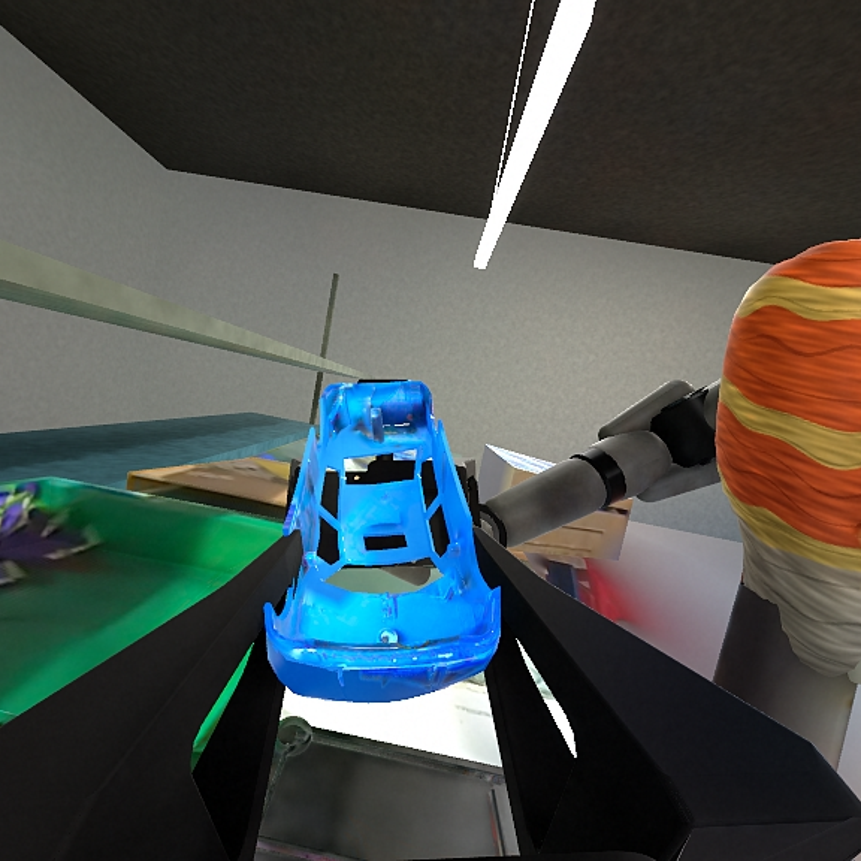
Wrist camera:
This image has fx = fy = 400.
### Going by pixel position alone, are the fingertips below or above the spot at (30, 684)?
above

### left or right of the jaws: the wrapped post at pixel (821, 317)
right

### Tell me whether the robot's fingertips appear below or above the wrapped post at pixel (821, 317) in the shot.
below

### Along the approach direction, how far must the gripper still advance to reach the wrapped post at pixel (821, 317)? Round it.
0.02 meters

